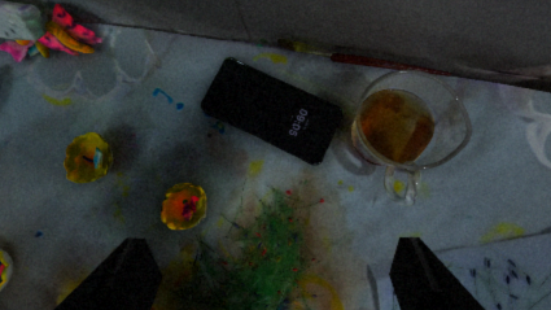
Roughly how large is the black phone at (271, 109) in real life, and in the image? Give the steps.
Real span ≈ 16.3 cm
Opposite edges: (212, 81), (332, 138)
Span in the image = sqrt((332 - 212)^2 + (138 - 81)^2) = 133 px
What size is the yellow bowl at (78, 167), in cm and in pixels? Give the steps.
Real span ≈ 6.2 cm
Opposite edges: (63, 163), (112, 152)
Span in the image = sqrt((112 - 63)^2 + (163 - 152)^2) = 50 px
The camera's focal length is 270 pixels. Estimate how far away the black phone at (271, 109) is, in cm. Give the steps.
Distance from the camera = focal length * real span / span in the image = 270 * 16.3 / 133 = 33.1 cm
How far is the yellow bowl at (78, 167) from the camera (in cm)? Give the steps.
Distance from the camera = focal length * real span / span in the image = 270 * 6.2 / 50 = 33.5 cm
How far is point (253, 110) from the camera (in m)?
0.327
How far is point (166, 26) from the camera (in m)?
0.364
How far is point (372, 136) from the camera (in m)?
0.263
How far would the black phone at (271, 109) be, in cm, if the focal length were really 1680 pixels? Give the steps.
Distance from the camera = focal length * real span / span in the image = 1680 * 16.3 / 133 = 205.9 cm
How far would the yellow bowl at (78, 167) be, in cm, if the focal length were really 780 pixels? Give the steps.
Distance from the camera = focal length * real span / span in the image = 780 * 6.2 / 50 = 96.7 cm
